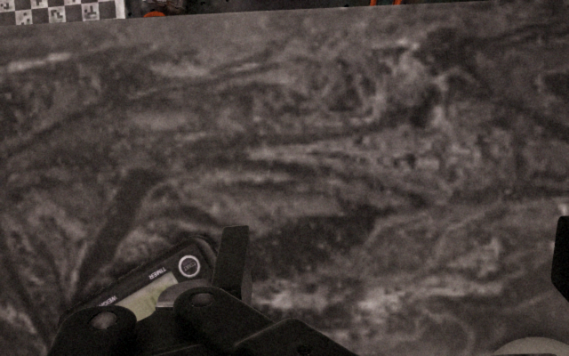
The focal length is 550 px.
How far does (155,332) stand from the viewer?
10.8 cm

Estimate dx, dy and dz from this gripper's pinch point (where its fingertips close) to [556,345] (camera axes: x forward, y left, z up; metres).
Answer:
(0.182, -0.141, -0.091)

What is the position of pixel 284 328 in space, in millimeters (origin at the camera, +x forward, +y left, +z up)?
(90, 0, -25)

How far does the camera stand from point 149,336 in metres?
0.107

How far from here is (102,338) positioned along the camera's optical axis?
0.097m

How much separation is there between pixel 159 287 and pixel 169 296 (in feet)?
0.901

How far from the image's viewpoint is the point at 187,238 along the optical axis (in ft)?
1.248

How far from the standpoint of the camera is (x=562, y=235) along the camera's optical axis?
5.89 inches

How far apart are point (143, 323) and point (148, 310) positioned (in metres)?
0.289

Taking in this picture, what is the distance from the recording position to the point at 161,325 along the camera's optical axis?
0.362ft

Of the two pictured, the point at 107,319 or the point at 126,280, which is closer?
the point at 107,319

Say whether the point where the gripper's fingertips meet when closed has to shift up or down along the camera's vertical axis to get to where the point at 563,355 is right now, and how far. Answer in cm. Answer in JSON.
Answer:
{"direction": "down", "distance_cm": 9.1}

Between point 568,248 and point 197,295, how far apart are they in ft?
0.331

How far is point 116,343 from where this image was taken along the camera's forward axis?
96 millimetres

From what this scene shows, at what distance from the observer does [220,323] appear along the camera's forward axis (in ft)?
0.327

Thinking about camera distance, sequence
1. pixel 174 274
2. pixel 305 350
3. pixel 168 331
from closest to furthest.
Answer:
pixel 305 350 < pixel 168 331 < pixel 174 274

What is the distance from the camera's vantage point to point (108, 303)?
1.273 feet

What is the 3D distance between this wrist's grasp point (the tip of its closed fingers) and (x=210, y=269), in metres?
0.233

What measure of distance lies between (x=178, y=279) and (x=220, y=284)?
274 mm

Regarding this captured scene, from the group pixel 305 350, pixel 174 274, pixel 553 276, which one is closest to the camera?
pixel 305 350

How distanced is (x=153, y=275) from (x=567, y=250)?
0.295 metres

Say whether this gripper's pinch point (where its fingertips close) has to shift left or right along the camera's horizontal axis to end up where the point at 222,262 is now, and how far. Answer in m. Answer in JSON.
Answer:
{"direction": "left", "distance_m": 0.048}

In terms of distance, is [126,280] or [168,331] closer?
[168,331]

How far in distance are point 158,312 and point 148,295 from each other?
283 mm

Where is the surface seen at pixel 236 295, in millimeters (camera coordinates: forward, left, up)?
(117, 10, -25)

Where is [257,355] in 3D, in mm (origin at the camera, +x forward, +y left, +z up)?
(85, 4, -28)

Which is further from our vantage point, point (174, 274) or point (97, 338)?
point (174, 274)
